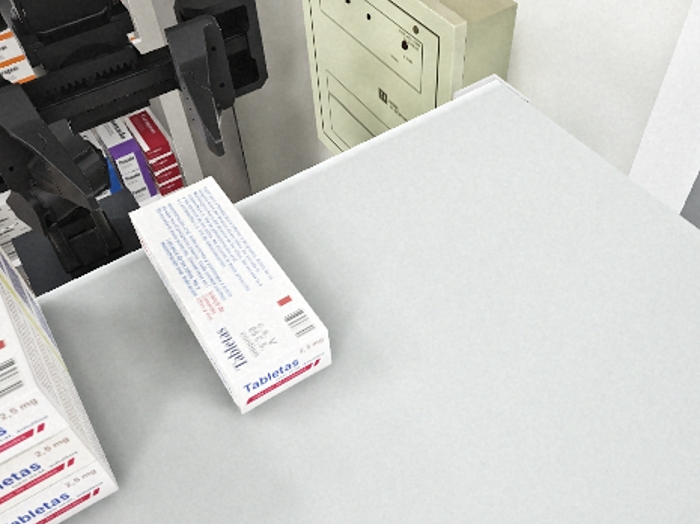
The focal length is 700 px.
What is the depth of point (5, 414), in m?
0.207
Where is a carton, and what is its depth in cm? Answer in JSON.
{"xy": [255, 295], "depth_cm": 29.0}
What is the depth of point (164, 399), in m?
0.291
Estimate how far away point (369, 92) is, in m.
1.021
